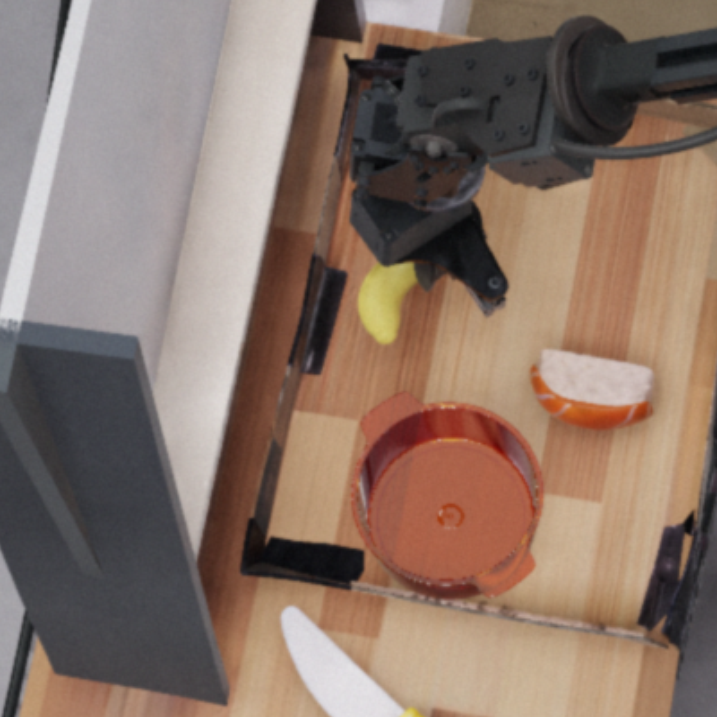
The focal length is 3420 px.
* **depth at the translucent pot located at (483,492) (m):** 1.57
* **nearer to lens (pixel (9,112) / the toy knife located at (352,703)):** toy knife located at (352,703)
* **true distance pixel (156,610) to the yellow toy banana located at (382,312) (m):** 0.18
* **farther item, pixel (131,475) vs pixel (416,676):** pixel (416,676)
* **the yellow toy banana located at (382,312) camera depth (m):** 1.52
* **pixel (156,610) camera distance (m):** 1.43
